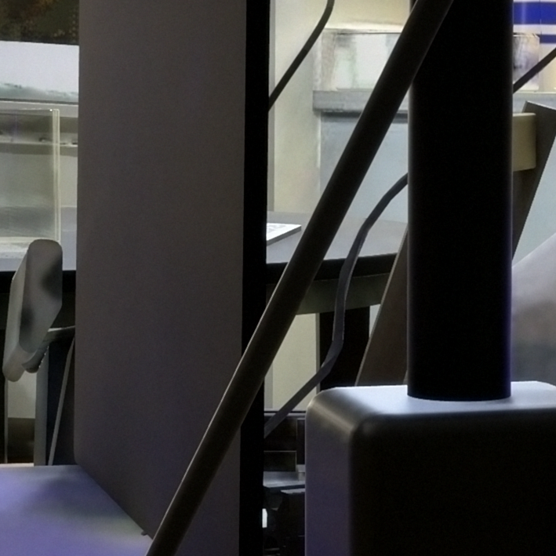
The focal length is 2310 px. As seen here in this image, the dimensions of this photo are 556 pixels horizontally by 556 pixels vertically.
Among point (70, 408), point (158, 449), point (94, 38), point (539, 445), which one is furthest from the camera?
point (70, 408)

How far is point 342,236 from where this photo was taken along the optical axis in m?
2.734

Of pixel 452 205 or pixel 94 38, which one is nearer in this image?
pixel 452 205

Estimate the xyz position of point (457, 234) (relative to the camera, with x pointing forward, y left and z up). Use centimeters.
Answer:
(56.1, -4.4, 1.0)

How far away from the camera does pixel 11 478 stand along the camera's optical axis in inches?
37.42

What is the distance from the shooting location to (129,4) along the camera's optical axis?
0.860 metres

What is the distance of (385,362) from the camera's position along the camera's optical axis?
229.5 cm

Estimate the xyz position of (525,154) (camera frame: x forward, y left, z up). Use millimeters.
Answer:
(2557, -275, 136)

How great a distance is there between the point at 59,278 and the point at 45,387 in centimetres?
5.5

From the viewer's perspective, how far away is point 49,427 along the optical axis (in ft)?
3.559

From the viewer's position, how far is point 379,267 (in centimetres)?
245.1

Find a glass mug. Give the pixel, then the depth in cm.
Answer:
(6, 224), 235.8 cm

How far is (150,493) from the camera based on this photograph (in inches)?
32.06

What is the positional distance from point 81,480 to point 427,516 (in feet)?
1.380

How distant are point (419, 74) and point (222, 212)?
5.68 inches

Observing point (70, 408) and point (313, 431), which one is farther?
point (70, 408)

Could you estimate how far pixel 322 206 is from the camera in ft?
1.002

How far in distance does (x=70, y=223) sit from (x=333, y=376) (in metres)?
0.399
